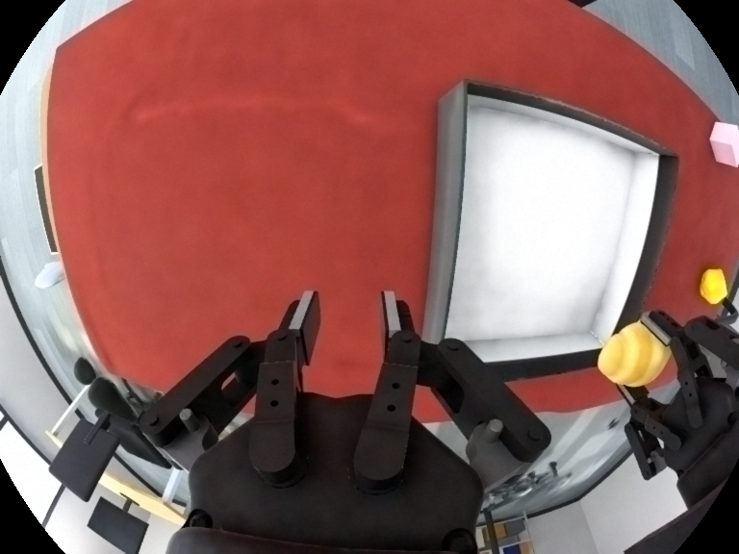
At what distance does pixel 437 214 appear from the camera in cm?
23.5

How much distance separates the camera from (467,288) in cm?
27.8

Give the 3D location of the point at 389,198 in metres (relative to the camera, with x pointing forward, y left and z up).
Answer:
(0.244, -0.017, 0.069)

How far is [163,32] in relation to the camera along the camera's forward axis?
0.516 feet

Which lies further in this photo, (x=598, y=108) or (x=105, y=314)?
(x=105, y=314)

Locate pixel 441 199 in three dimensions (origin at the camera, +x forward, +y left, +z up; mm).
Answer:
(219, -58, 63)

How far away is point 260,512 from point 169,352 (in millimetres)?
395

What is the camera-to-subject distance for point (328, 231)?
25.8 cm

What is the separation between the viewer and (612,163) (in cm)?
21.2

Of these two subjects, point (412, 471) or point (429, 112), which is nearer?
point (412, 471)

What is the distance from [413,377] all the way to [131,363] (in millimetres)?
520

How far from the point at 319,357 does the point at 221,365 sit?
0.787 ft

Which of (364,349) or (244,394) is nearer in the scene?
(244,394)

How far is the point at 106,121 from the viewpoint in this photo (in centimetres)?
19.3

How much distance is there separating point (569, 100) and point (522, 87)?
56mm

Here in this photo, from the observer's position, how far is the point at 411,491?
5.6 cm

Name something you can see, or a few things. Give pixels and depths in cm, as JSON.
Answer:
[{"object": "open box", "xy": [555, 221], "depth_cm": 24.5}, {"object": "golden croissant", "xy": [637, 361], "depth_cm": 14.0}]

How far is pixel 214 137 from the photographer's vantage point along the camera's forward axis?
8.51 inches
